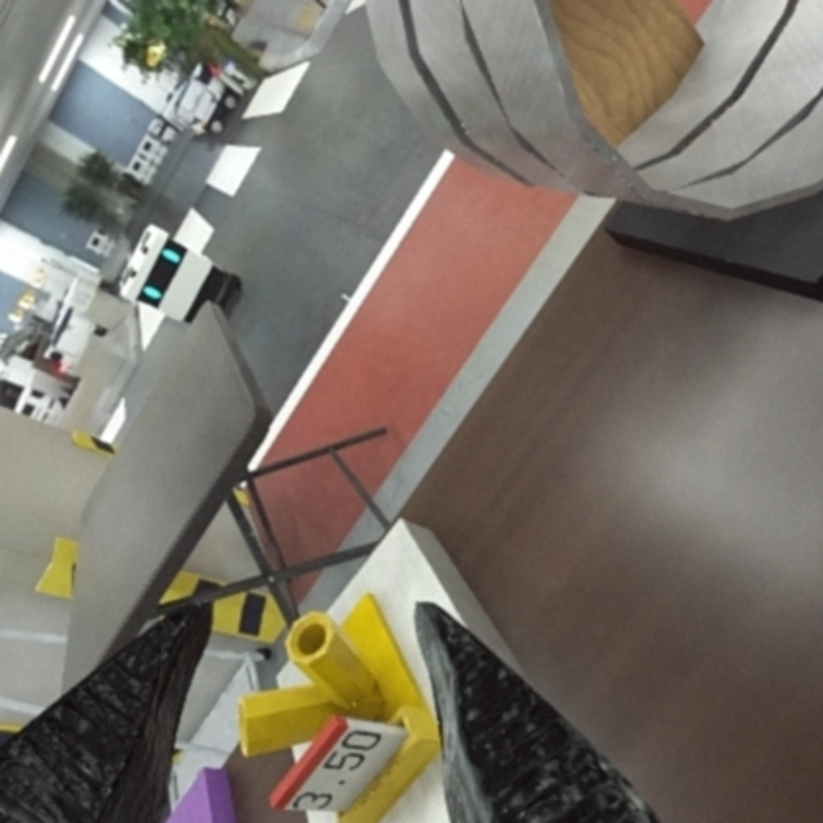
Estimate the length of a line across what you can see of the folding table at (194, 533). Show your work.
Physical size ≈ 67.0 cm
Edges: (100, 477), (293, 593)
Size in the image = √((293 − 100)² + (593 − 477)²) = 225 px
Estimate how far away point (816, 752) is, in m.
0.140
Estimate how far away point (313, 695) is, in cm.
21.8
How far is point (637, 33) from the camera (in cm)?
19.8
